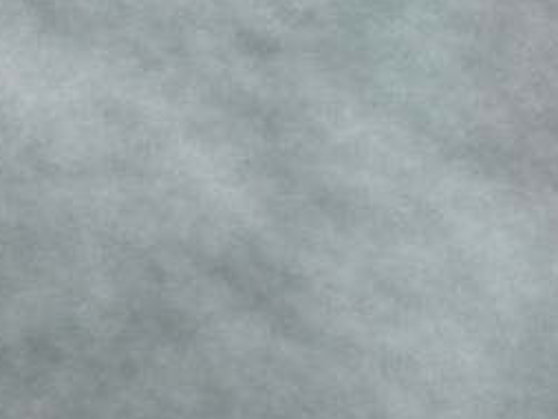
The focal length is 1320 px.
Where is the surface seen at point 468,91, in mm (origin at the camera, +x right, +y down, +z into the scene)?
(139, -87, 968)

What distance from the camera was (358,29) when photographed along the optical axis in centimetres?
98.7

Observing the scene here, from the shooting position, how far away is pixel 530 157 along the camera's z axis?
94.9 cm

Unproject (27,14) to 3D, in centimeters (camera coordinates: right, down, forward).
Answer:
(-19.0, -14.7, 99.4)

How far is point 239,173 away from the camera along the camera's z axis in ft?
3.105

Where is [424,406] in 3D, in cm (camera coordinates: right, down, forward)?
(9.7, 13.2, 88.5)

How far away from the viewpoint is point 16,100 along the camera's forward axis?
0.968 m

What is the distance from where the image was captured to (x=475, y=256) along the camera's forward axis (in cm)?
92.3

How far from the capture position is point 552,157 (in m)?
0.949

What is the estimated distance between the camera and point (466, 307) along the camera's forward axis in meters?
0.910

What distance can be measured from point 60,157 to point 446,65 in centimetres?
29.1

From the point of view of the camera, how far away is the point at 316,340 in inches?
35.52

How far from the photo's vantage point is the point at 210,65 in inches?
38.48
